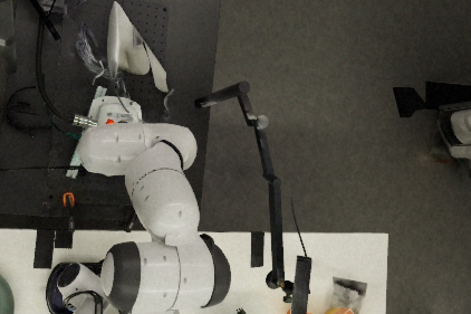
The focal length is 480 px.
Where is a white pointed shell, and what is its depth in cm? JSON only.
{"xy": [121, 46], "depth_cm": 140.2}
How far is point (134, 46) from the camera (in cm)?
140.6
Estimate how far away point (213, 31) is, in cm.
152.8
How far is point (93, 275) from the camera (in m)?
1.139
